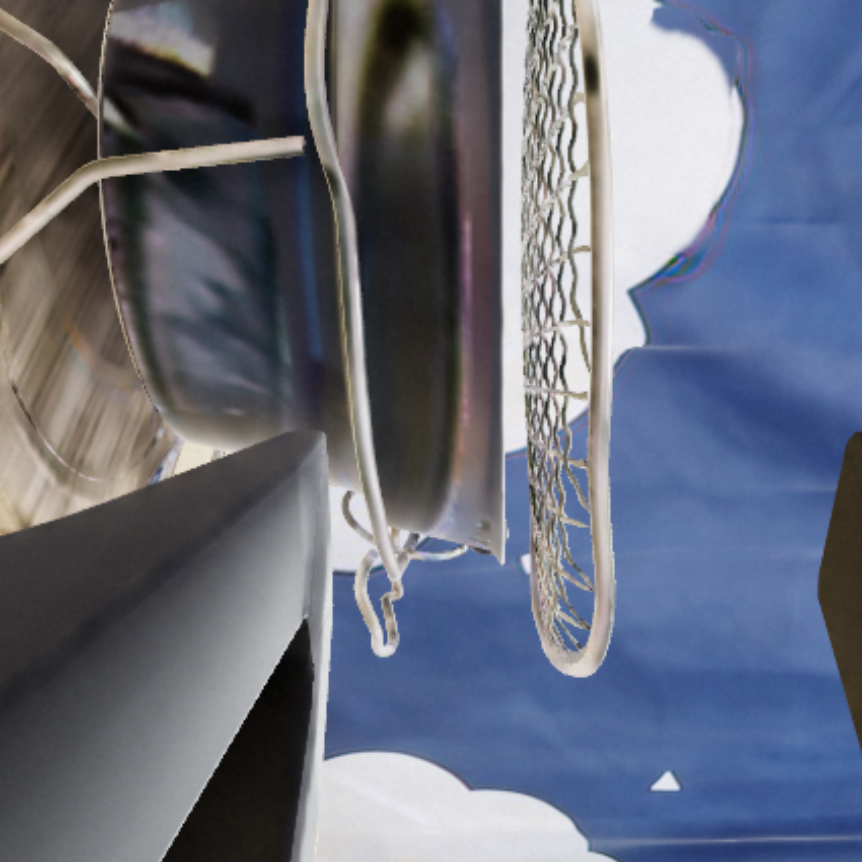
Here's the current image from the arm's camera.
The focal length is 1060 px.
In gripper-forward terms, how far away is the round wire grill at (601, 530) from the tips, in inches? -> Roughly 4.9 inches.
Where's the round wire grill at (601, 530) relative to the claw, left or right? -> Right.
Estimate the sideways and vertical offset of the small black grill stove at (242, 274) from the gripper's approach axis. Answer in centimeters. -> 5.6 centimeters to the left, 4.5 centimeters down.
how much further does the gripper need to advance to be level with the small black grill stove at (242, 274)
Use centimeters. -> Roughly 18.0 centimeters.
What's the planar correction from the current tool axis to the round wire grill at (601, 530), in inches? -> 1.0 inches to the right, 3.2 inches down.
